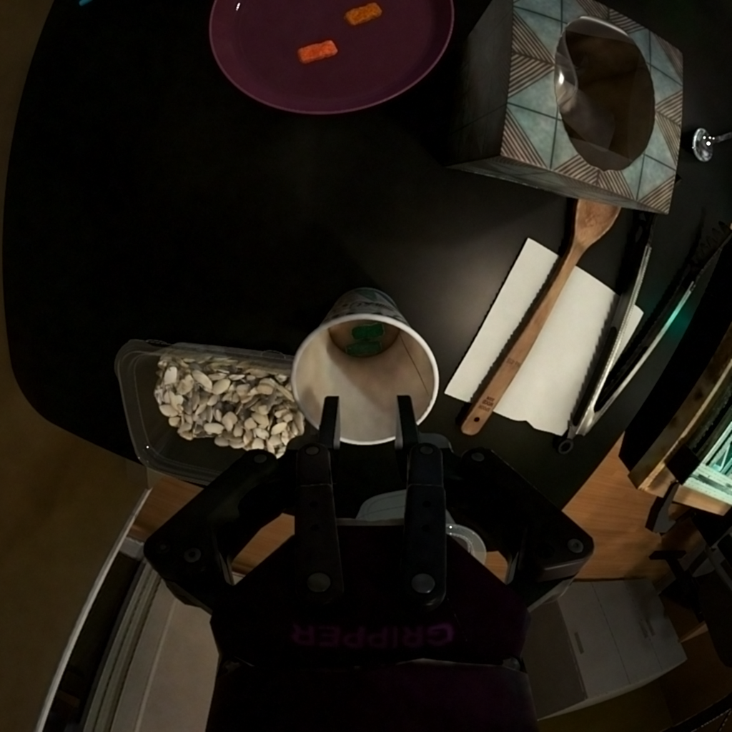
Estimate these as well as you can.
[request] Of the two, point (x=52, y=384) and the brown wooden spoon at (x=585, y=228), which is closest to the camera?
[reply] The brown wooden spoon at (x=585, y=228).
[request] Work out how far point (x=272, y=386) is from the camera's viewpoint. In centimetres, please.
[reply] ~31.1 cm.
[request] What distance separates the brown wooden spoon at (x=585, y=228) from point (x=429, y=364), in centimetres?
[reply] ~19.9 cm.
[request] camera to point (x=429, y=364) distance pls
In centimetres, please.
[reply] ~21.8 cm.
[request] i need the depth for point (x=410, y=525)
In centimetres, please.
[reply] ~9.5 cm.
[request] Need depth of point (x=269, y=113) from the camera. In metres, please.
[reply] ~0.238 m.
